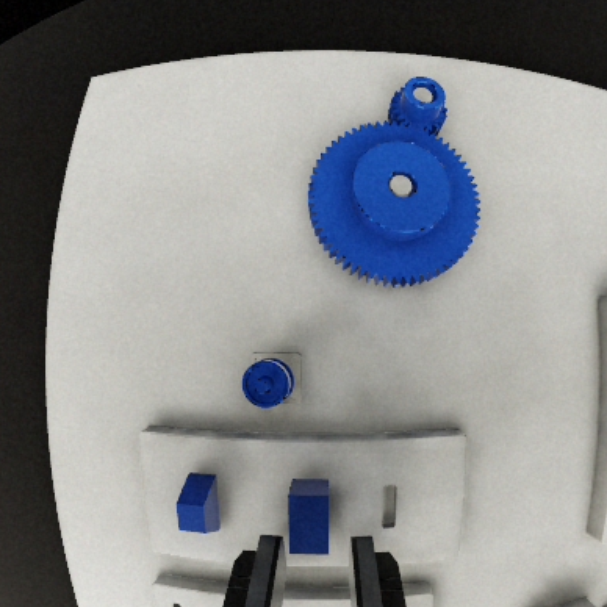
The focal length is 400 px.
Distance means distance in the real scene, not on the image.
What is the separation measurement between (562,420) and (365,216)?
0.365ft

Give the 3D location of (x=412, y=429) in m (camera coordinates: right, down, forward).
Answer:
(0.038, 0.045, 0.134)

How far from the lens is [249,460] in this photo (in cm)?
12.8

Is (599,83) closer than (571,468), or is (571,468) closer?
(571,468)

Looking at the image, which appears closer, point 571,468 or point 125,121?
point 571,468

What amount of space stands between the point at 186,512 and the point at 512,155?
18.1cm

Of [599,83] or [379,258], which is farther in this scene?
[599,83]

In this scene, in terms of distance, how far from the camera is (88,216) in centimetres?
15.1

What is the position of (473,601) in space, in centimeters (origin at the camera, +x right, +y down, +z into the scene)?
(6.8, 12.5, 12.3)

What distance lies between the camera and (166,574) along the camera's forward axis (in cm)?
13.1

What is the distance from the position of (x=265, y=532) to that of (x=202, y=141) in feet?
0.50

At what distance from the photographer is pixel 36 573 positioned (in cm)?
14.1

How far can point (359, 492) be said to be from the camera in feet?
0.41

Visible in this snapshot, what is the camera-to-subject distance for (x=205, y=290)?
0.472 feet

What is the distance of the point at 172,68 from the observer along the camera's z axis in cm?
15.7

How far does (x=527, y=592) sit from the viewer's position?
0.12m

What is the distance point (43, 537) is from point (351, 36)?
285 millimetres
